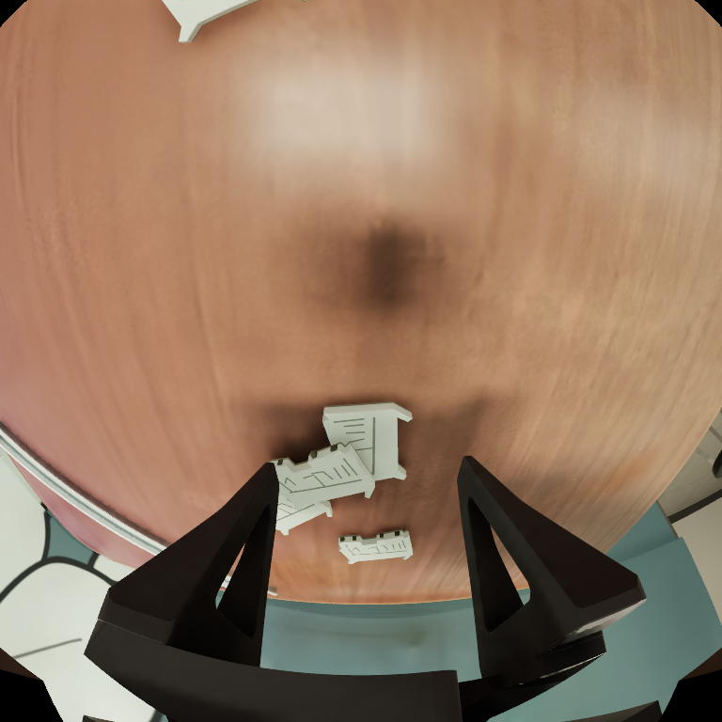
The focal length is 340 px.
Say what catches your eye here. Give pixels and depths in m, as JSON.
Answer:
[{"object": "grey terminal block", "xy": [375, 440], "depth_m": 0.144}, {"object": "silver rail", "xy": [18, 445], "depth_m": 0.164}]

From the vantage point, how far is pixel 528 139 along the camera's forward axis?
8.6 centimetres

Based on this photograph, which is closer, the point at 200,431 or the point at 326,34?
the point at 326,34

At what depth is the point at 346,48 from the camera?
0.072 meters

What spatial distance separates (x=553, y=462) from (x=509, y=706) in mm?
137

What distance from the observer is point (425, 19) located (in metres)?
0.065

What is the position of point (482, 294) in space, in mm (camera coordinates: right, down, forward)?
(44, -24, 116)

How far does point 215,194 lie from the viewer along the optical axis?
0.096 m

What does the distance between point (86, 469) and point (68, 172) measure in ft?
0.646

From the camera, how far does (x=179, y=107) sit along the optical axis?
0.079 meters

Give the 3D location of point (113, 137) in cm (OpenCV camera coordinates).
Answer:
(-9.0, -8.1, 8.0)

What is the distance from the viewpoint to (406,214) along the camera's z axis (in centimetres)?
10.2

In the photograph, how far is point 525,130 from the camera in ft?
0.276

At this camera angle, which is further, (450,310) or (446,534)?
(446,534)

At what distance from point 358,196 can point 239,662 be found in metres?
0.145

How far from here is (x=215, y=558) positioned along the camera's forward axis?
6.4 centimetres

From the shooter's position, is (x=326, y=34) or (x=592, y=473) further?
(x=592, y=473)

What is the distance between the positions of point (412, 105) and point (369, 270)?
0.188 ft
